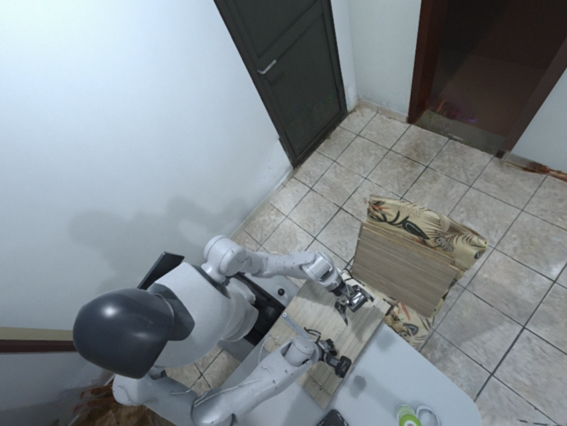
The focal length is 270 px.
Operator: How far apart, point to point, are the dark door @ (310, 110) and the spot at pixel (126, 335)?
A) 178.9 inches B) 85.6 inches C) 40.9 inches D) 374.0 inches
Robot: B
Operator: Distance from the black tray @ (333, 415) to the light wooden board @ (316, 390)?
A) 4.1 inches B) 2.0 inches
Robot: A
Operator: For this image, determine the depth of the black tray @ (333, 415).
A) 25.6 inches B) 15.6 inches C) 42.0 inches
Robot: C
